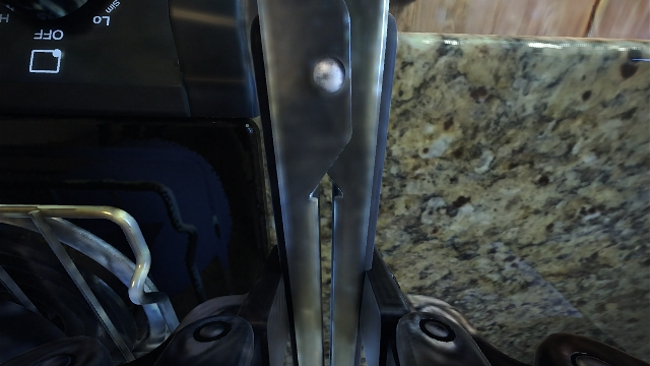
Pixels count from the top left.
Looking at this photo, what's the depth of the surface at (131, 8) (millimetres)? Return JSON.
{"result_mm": 103}
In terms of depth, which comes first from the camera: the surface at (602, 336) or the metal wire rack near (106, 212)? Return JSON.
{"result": "metal wire rack near (106, 212)"}
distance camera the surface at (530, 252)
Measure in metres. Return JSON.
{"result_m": 0.162}
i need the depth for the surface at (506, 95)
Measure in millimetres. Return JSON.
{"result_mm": 117}
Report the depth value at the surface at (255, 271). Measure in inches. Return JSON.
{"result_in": 6.0}
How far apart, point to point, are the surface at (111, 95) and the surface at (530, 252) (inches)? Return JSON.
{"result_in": 10.8}
